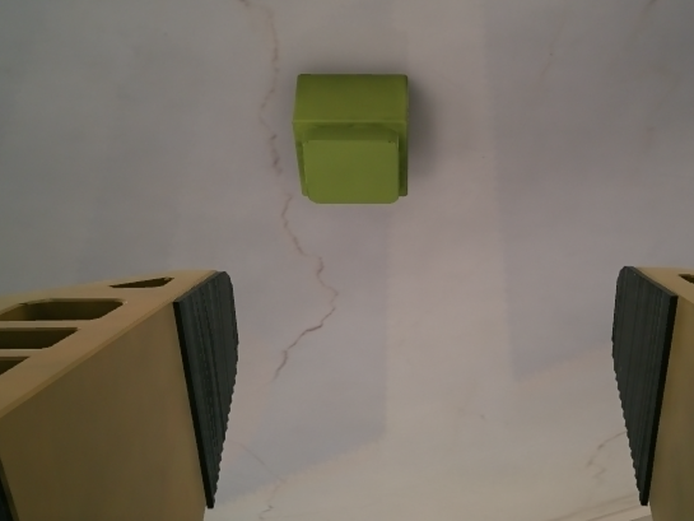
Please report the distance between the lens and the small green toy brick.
25.2 centimetres
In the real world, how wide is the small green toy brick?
3.2 centimetres
